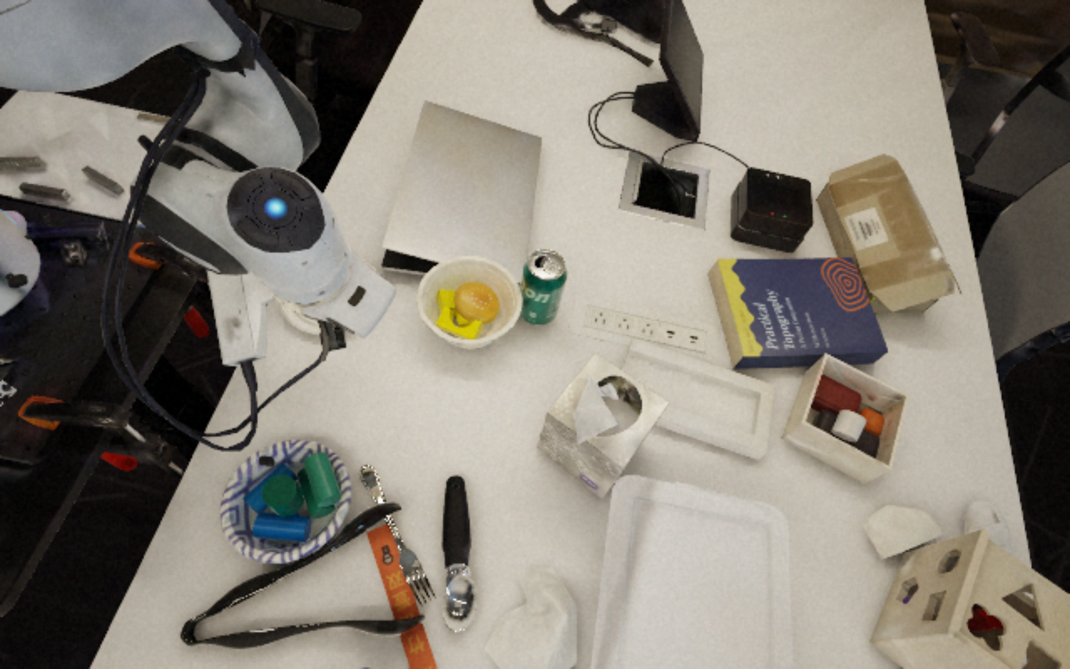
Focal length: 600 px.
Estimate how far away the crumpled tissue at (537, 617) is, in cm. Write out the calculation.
True span ~ 9.3 cm
Opposite edges: (500, 617), (576, 617)
Span in the image = 576 - 500 = 76 px
Distance = focal length * true span / span in the image = 600 * 9.3 / 76 = 73.4 cm
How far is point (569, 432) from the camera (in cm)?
71.5
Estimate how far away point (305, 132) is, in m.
0.540
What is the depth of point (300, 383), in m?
0.842
